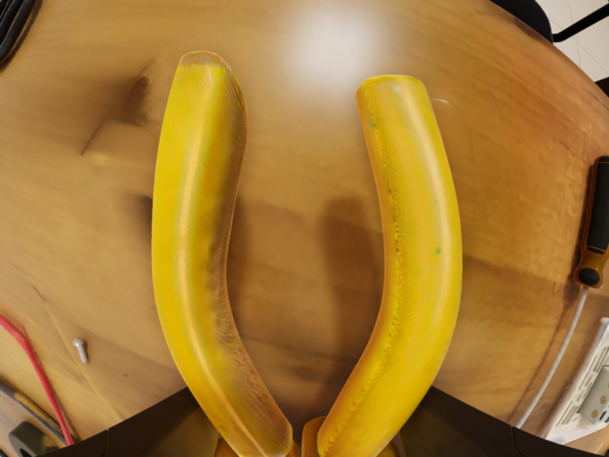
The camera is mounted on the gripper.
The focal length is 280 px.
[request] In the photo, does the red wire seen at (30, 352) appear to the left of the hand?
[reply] Yes
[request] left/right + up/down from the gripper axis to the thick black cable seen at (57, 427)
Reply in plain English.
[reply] You'd move 13.9 cm left and 6.9 cm down.
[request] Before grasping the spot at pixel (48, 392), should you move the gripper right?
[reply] No
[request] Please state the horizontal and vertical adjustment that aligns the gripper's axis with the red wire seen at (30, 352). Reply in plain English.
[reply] You'd move 13.4 cm left and 1.7 cm down.
